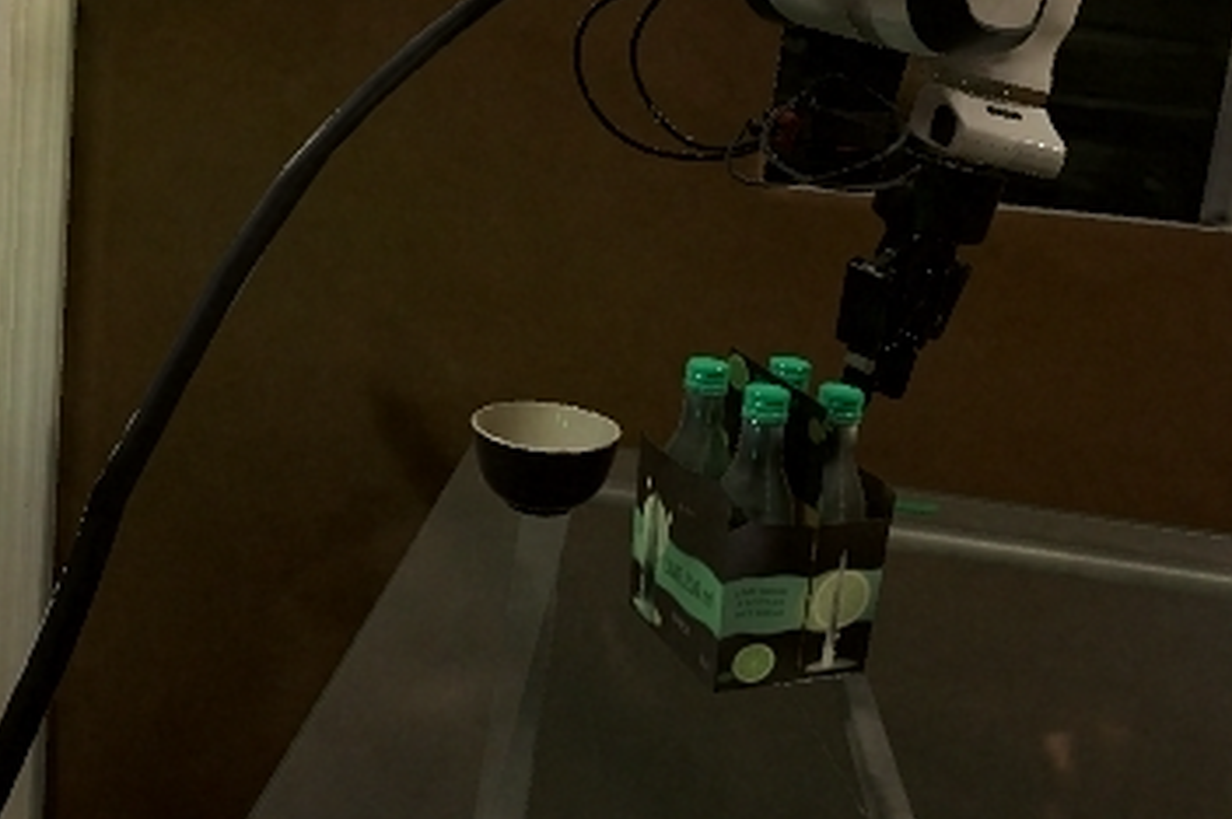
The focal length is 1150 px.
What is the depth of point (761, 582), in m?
0.636
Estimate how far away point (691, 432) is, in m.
0.690
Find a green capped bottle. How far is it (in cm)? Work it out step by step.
Location: (747, 477)
Opposite edges: (751, 416), (760, 521)
Apparent size = √((760 − 751)² + (521 − 416)²) = 105 px
True size ≈ 5.7 cm
Distance = focal length × true size ÷ apparent size = 1150 × 5.7 ÷ 105 = 62.4 cm
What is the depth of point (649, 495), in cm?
70.8
